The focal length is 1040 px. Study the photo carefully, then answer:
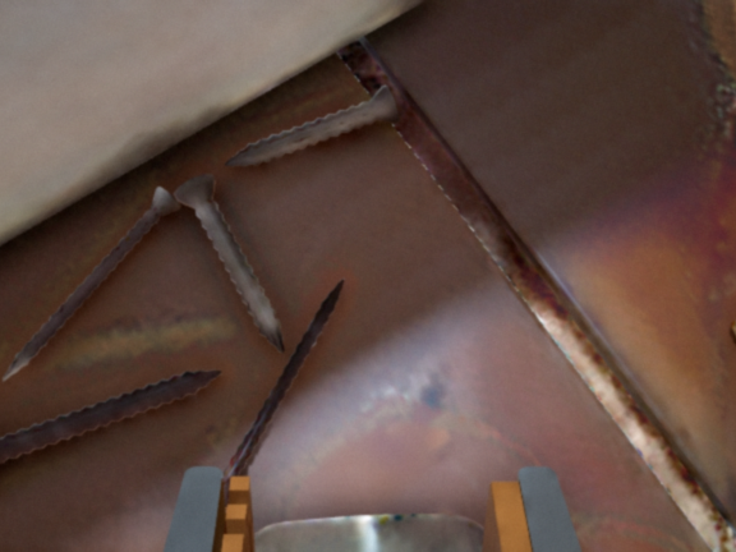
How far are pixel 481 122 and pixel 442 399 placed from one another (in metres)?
0.043

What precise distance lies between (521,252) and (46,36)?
75 millimetres

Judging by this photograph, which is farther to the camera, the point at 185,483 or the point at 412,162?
the point at 412,162

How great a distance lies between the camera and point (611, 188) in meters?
0.155

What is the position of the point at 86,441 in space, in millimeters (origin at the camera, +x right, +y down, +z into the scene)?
(-39, 23, 143)

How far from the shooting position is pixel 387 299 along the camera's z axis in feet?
0.491

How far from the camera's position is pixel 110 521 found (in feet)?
0.458

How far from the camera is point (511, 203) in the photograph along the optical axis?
0.506ft

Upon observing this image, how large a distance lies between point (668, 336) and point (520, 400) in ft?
0.077

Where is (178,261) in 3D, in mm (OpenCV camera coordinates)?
(-28, -2, 151)

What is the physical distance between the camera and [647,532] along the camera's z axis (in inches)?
5.54

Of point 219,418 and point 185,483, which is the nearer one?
point 185,483

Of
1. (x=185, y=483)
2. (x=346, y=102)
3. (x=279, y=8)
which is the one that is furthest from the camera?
(x=346, y=102)

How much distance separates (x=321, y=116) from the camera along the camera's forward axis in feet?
0.518

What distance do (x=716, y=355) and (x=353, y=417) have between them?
52 millimetres

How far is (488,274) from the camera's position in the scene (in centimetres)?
15.1

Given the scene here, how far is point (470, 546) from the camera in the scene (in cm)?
13.6
